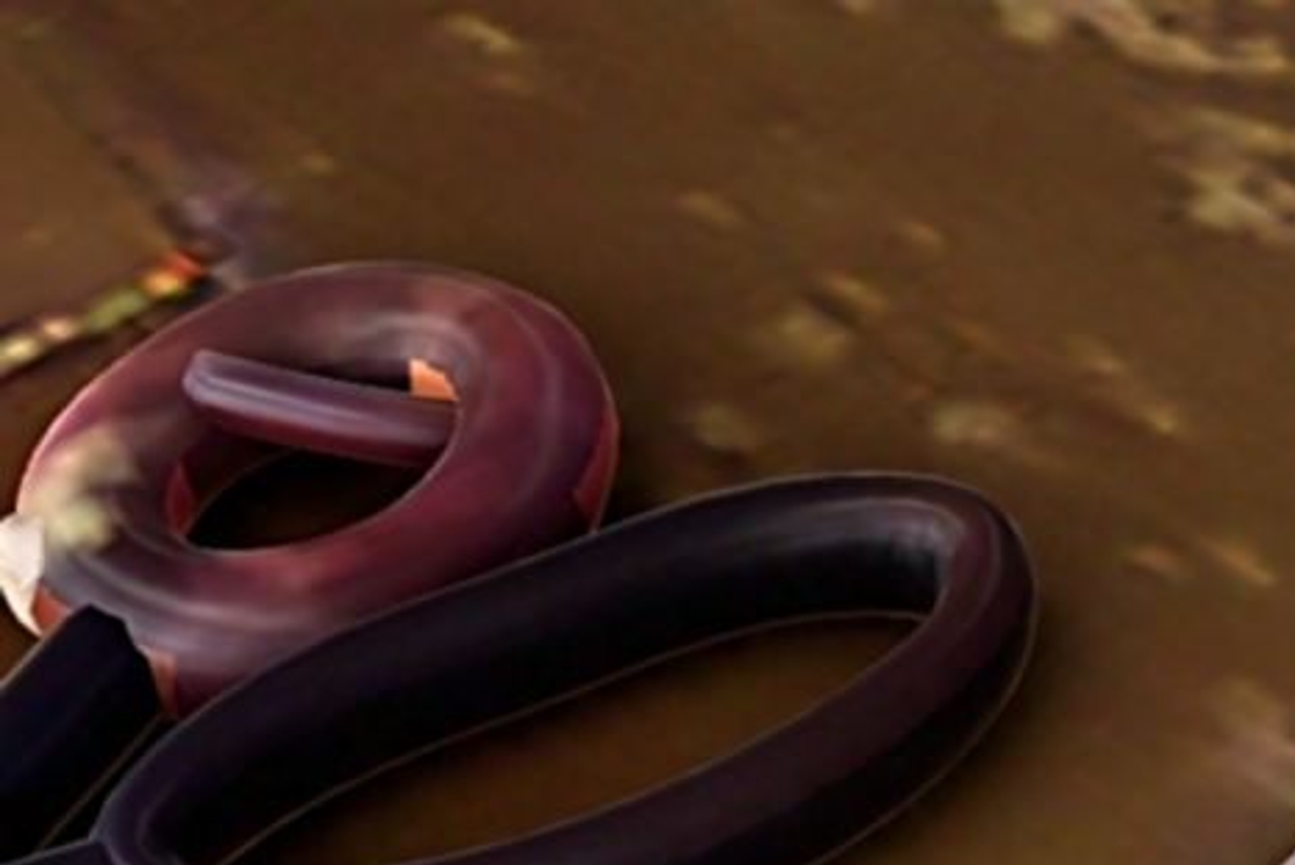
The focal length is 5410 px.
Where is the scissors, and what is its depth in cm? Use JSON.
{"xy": [512, 477], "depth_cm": 50.7}
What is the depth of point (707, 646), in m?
0.52
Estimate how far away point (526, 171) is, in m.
0.57
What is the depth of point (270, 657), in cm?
49.4
